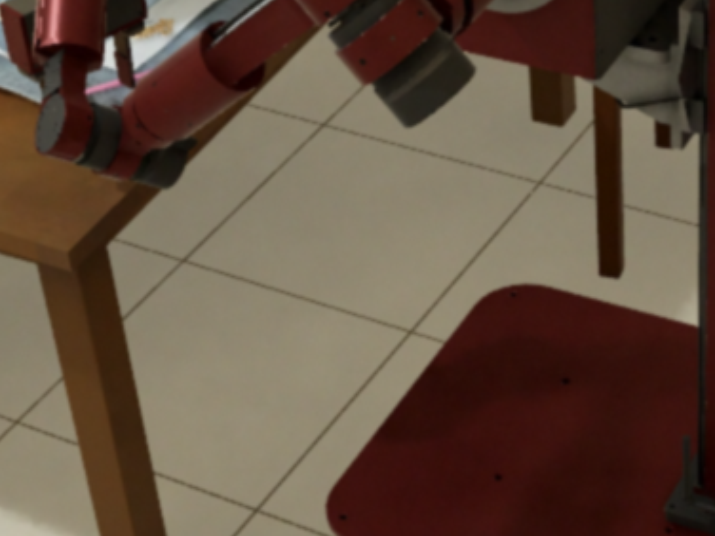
<question>Along the viewing direction, how far away is the white paper strip at (172, 6)?</question>
<answer>276 centimetres</answer>
<question>Along the viewing direction, how far away is point (592, 360)?</question>
<answer>277 centimetres</answer>
<question>Along the viewing direction, how far away is point (529, 33)?</question>
<answer>211 centimetres</answer>
<question>Along the viewing direction, how far away is point (491, 525)?</question>
<answer>255 centimetres</answer>
<question>Along the viewing direction, how far away is point (628, 466)?</question>
<answer>260 centimetres</answer>
<question>Along the viewing direction, how far away is point (495, 54)?</question>
<answer>214 centimetres</answer>
